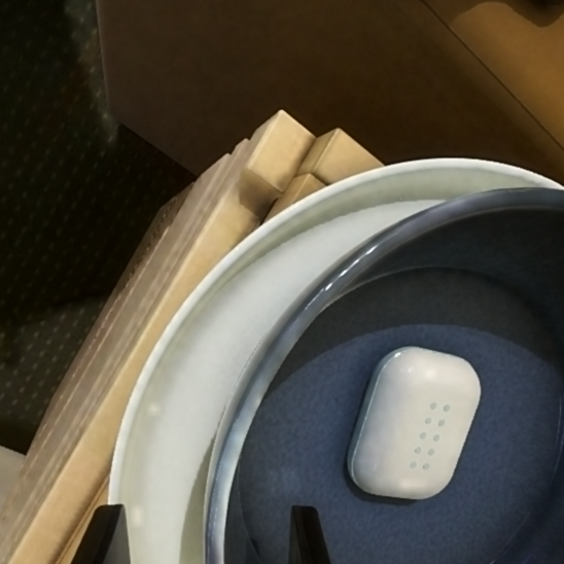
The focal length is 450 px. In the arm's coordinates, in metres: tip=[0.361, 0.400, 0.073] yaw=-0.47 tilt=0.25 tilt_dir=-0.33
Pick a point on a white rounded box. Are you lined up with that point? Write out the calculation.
White rounded box: pixel (406, 459)
Going straight down, the gripper lands at: (203, 514)
Offset right in the image ≈ 0.081 m
Offset up in the image ≈ -0.007 m (measured in the arm's xy plane; from this camera angle, the point appears above the landing spot)
Image right, in the arm's axes = (cos(yaw), sin(yaw)) = (cos(-0.47), sin(-0.47)) = (0.892, -0.453)
Image up, in the arm's axes = (-sin(yaw), cos(yaw)) = (0.453, 0.892)
Move = offset right × image right + offset up × image up = 0.081 × (0.892, -0.453) + (-0.007) × (0.453, 0.892) = (0.069, -0.043) m
New position = tip + move = (0.361, 0.400) + (0.069, -0.043) = (0.430, 0.357) m
Distance to move = √(0.069² + (-0.043)²) = 0.081 m
Lined up (within 0.02 m)? 0.081 ≥ 0.02, so no
